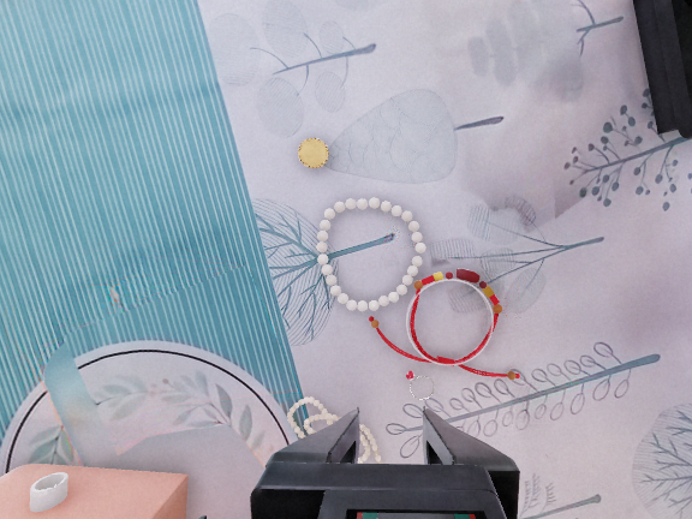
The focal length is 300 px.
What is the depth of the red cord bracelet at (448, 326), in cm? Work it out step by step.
True span ≈ 6.8 cm
Edge pixels: (440, 365), (462, 268)
Span in pixels = √((462 − 440)² + (365 − 268)²) = 99 px
Distance from the camera = focal length × true span ÷ span in pixels = 300 × 6.8 ÷ 99 = 20.6 cm
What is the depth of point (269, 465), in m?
0.090
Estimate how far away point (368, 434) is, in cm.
21.1
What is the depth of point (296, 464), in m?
0.090
